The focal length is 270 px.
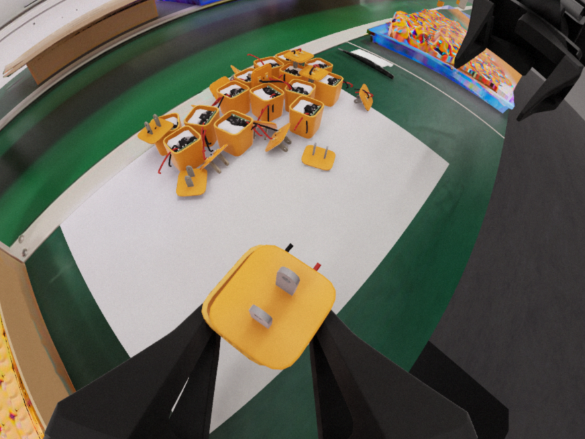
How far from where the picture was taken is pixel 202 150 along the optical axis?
25.4cm

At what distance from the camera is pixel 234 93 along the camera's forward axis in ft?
0.93

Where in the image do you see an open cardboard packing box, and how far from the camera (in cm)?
(31, 334), 13.6 cm

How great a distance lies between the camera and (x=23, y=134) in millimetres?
311

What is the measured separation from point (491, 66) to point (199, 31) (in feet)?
2.21

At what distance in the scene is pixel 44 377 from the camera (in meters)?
0.12

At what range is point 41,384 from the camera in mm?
109

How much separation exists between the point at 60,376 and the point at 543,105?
488 millimetres

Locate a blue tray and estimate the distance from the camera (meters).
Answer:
(486, 95), 0.404 meters

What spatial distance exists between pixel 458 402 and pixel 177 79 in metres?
1.05

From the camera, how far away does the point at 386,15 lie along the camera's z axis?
65.6 centimetres

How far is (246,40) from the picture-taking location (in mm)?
459

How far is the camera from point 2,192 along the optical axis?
24.7 cm

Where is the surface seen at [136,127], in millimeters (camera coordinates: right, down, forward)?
(-214, -130, 314)

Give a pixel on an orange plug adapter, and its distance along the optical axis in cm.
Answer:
(189, 141), 24.3 cm

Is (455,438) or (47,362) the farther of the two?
(47,362)

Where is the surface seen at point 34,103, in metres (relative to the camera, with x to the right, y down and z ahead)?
(-0.568, -0.273, 0.362)

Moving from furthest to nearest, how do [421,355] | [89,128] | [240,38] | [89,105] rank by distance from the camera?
[421,355]
[240,38]
[89,105]
[89,128]

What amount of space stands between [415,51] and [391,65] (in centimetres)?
7.5

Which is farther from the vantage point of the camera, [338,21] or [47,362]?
[338,21]
